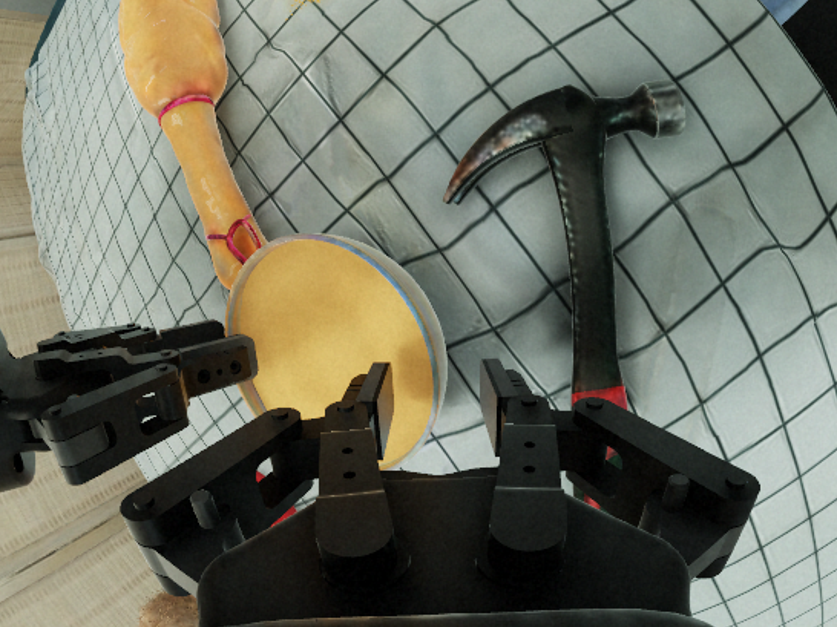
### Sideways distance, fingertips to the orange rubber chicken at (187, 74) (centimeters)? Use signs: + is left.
15.4

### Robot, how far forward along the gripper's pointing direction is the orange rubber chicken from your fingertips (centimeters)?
7.3

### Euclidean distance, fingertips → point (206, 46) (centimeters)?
24.8

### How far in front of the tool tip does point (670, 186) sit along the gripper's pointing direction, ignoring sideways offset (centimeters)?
1.9

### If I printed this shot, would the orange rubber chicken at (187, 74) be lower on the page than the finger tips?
no

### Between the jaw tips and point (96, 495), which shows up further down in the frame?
point (96, 495)

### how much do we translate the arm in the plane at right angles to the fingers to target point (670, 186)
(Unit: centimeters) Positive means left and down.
-10.6, -8.1

